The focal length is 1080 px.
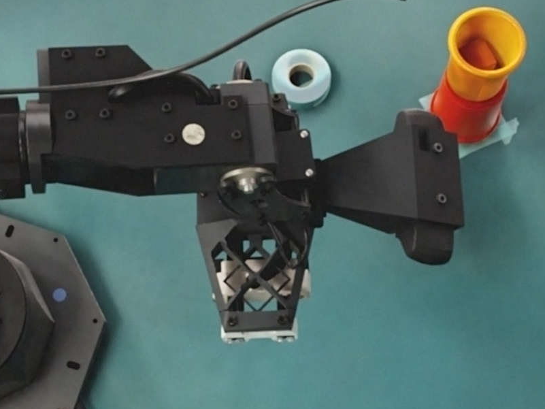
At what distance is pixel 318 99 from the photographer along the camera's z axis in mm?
961

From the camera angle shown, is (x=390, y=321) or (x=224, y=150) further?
(x=390, y=321)

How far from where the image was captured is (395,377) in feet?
2.93

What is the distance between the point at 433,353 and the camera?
35.36 inches

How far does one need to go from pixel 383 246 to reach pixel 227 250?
0.33 m

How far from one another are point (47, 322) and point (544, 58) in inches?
19.55

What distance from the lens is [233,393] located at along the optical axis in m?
0.89

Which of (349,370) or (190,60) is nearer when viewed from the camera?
(349,370)

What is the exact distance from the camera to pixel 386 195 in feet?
1.94

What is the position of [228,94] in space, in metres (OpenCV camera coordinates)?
(-0.022, -0.053, 0.528)

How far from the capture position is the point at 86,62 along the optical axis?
521mm

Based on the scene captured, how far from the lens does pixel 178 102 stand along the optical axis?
520 millimetres

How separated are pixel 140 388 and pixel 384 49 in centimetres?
37.4

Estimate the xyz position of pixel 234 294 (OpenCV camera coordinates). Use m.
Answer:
(-0.022, 0.052, 0.621)

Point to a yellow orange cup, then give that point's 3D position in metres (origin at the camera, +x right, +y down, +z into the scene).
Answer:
[503,47], at (0.187, -0.127, 0.876)

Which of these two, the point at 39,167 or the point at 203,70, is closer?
the point at 39,167

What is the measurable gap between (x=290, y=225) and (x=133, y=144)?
0.14 metres

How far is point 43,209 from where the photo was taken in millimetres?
946
